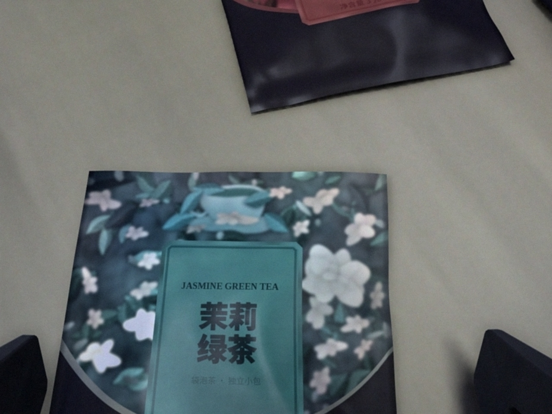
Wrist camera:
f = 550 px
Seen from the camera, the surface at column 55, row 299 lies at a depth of 13.7 centimeters.
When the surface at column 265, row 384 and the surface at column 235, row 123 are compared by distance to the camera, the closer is the surface at column 265, row 384.
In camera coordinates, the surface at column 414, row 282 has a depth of 14.1 centimeters.
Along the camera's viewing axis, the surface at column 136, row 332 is 13.1 centimeters out.
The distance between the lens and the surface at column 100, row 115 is 15.8 centimeters.
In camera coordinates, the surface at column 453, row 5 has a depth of 17.2 centimeters.
